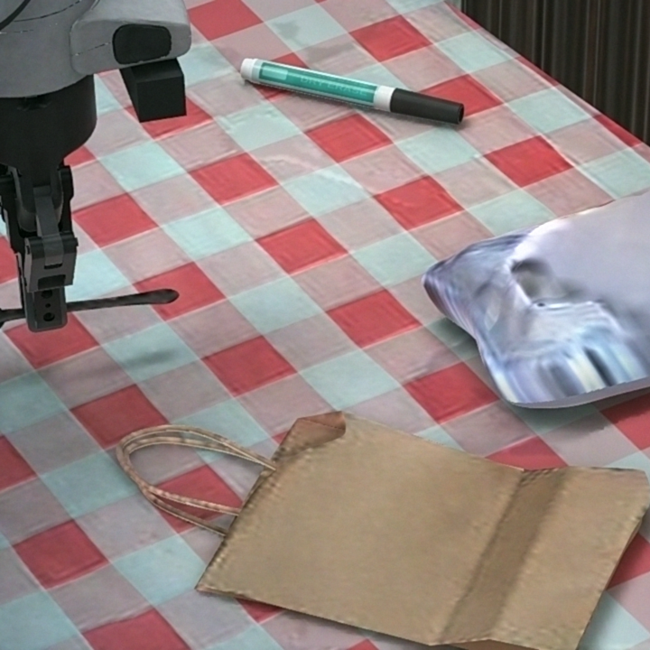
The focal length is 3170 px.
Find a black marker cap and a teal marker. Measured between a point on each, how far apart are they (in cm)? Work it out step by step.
Black marker cap: at (408, 106), depth ≈ 197.1 cm
Teal marker: at (350, 86), depth ≈ 198.0 cm
Difference across the image ≈ 3.9 cm
Depth difference = 198.0 - 197.1 = 0.9 cm
Total distance = √(difference across the image² + depth difference²) = √(3.9² + 0.9²) = 4.0 cm
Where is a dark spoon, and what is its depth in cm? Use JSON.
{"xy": [116, 301], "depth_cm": 176.6}
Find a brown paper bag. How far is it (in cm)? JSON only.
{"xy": [417, 524], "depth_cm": 167.3}
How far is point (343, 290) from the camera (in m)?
1.841
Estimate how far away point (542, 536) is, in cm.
165.6
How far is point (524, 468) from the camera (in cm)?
172.0
